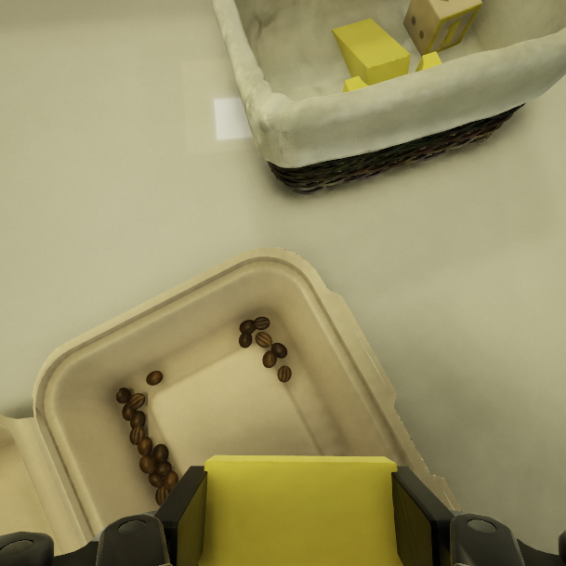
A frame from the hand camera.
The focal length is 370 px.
### dist the yellow block seen at (307, 493) to the small wooden cube seen at (430, 26) in inches?
Around 10.9 in, point to point.

### dist the point at (384, 160) to the point at (338, 544) in inches?
Around 7.8 in, point to point.

### dist the point at (448, 560) to the point at (221, 114) in inches?
Around 10.6 in, point to point.

### dist the point at (518, 91) to the point at (138, 4) in inches?
Around 10.3 in, point to point.

### Work out how far the point at (384, 160) is from the camera's viewpoint. Use inches.
8.9 in from the camera.

